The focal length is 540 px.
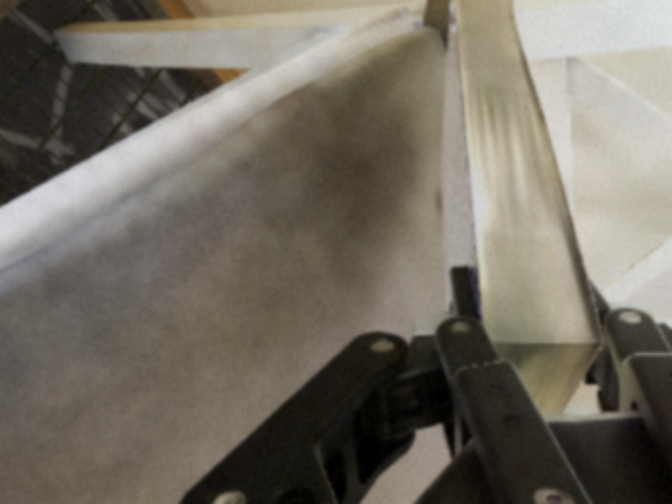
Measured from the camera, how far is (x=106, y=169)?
7.72 inches

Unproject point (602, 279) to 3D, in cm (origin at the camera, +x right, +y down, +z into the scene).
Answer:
(51.5, 5.3, 96.8)

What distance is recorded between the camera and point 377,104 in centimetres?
28.6

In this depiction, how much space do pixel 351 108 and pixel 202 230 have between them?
10.2 cm

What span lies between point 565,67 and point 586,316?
0.283 meters

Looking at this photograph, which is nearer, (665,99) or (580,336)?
(580,336)

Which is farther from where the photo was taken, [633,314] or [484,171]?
[484,171]

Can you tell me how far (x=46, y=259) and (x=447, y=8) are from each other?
28.4 cm

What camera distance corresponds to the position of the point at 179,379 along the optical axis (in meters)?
0.201

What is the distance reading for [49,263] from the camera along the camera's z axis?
0.175 metres

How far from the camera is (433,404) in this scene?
0.121 metres

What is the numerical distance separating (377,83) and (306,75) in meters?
0.038

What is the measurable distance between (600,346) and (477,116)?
8.9 cm

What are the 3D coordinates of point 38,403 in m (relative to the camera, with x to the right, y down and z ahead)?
(-0.079, 0.041, 0.167)

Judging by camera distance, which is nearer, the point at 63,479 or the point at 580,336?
the point at 580,336

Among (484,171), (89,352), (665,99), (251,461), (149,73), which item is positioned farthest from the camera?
(149,73)

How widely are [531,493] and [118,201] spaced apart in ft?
0.552

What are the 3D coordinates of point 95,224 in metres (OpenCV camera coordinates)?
(-0.074, -0.009, 0.189)

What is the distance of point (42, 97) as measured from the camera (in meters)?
0.662

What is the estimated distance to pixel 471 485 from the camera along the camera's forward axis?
81 mm

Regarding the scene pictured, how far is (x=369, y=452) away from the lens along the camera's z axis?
0.122 m

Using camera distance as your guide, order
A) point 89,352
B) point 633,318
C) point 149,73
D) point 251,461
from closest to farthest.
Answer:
point 251,461 → point 633,318 → point 89,352 → point 149,73

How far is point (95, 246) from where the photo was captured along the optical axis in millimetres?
183
